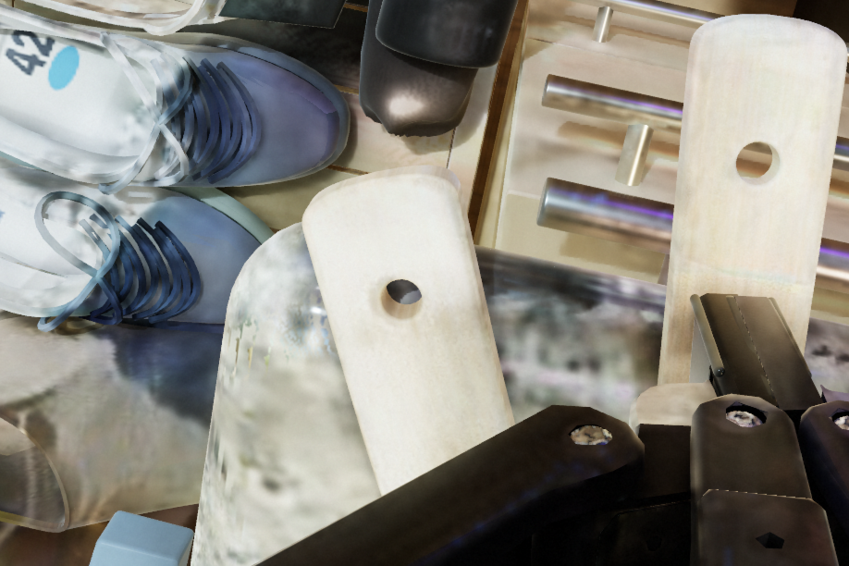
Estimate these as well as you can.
remaining stroke from the gripper tips to the wooden spoon at (427, 403) ... 0.7 centimetres.
point (382, 80) distance from fingertips ... 37.4 centimetres.
TCP centering move for the wooden spoon at (427, 403) ... Left by 4.9 centimetres, down by 1.4 centimetres.
fingertip plane to point (232, 124) ... 36.9 centimetres.
